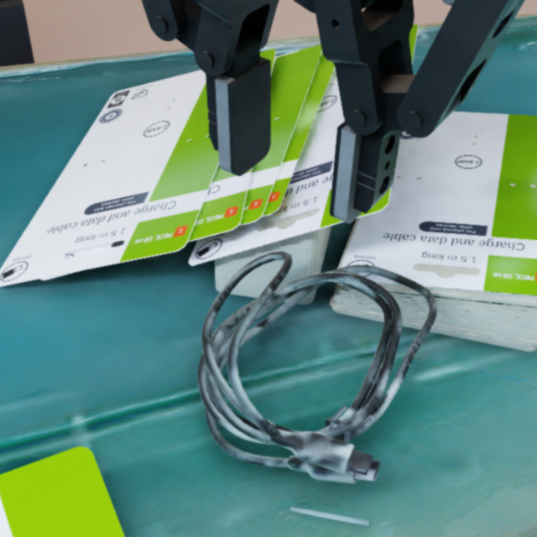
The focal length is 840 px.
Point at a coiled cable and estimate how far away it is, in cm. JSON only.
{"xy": [319, 457], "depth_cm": 29.2}
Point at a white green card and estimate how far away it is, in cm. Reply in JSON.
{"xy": [144, 196], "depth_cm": 40.8}
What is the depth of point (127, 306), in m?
0.39
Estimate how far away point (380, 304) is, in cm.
35.9
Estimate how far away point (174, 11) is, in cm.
26.6
